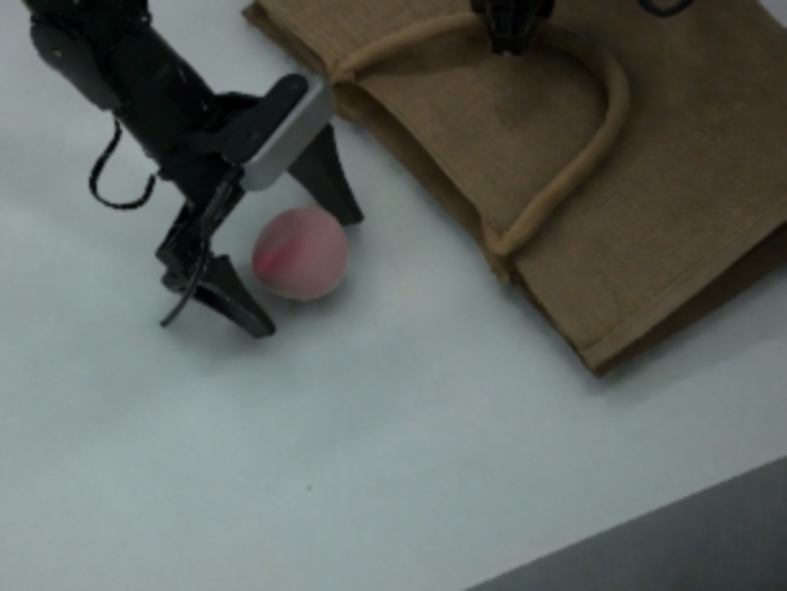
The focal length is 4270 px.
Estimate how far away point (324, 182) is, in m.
2.797
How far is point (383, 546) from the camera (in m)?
2.694
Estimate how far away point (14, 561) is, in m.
2.696
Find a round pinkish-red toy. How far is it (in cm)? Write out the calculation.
Location: (296, 250)
Edges: (252, 253), (348, 253)
Span in the image = 348 - 252 = 96 px
Actual span ≈ 6.3 cm
Distance = focal length × actual span / span in the image = 4270 × 6.3 / 96 = 280.2 cm
